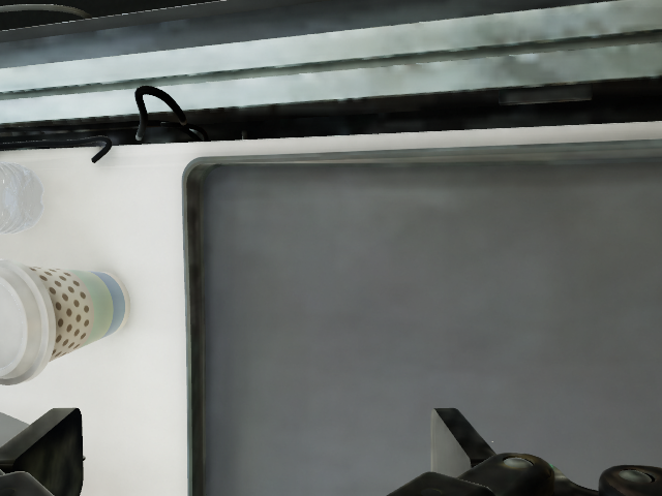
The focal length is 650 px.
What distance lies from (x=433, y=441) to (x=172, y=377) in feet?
1.431

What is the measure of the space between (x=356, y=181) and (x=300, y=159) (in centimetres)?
4.6

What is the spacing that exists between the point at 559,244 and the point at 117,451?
1.361 feet

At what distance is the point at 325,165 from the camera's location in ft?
1.637

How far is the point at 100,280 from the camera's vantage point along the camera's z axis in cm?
54.4

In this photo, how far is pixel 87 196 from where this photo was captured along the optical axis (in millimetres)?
578

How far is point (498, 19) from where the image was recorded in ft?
1.915

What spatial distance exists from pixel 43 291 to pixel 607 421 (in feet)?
1.309

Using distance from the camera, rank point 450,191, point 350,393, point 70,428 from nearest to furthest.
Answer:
1. point 70,428
2. point 450,191
3. point 350,393

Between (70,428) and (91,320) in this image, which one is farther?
(91,320)

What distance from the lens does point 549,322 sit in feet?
1.483

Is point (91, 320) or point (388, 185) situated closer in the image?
point (388, 185)

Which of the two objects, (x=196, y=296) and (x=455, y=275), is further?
(x=196, y=296)

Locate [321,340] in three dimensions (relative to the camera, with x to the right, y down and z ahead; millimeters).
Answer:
(-8, 72, 508)

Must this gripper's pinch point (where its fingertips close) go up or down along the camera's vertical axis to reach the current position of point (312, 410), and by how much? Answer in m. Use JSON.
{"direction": "down", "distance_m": 0.080}

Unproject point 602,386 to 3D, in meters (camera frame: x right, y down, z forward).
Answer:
(0.181, 0.093, 0.443)

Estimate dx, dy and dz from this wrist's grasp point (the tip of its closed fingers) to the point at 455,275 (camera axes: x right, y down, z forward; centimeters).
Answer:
(10.8, -2.9, 29.7)

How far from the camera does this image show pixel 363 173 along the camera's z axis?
49.0 cm

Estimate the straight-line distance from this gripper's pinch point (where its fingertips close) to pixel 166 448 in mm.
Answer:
429

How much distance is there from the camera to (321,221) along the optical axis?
0.503 m

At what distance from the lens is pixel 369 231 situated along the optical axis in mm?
490

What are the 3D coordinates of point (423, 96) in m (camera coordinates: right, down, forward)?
(0.094, -0.153, 0.667)

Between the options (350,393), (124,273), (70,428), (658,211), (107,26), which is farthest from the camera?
(107,26)

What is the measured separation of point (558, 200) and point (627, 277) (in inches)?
2.60

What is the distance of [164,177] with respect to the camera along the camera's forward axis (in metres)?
0.550

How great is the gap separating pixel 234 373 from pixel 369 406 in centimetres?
11.6

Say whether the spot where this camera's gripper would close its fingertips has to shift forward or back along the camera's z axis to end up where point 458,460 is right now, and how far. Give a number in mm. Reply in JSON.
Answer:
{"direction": "back", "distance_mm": 40}
